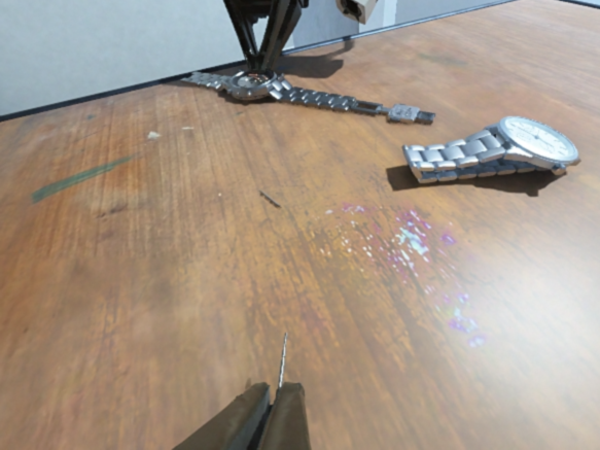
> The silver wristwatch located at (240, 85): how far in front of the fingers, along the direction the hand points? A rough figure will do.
18 centimeters
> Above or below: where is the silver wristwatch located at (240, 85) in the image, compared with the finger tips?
above
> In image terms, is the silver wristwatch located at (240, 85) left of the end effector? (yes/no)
yes
